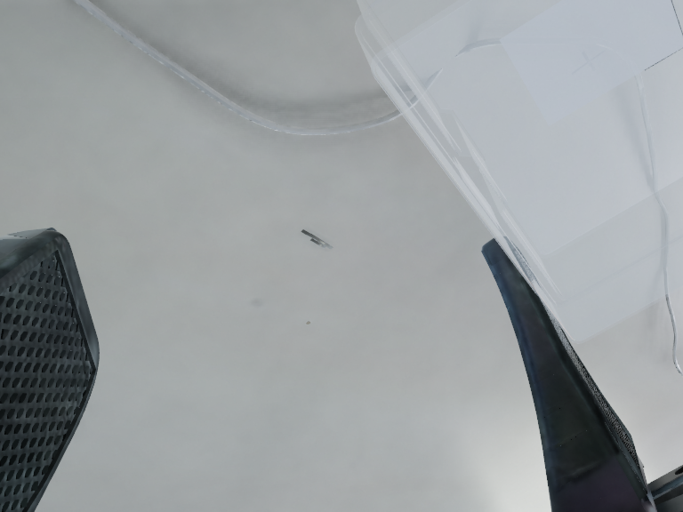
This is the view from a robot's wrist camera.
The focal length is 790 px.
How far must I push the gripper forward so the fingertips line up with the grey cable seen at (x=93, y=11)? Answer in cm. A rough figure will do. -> 9
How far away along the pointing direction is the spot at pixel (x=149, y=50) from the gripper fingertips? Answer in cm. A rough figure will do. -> 10
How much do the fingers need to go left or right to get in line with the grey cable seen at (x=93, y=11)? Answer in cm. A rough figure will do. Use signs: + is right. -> -8
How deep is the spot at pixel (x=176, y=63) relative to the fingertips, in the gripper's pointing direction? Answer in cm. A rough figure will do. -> 10
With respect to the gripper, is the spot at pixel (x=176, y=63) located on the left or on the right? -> left
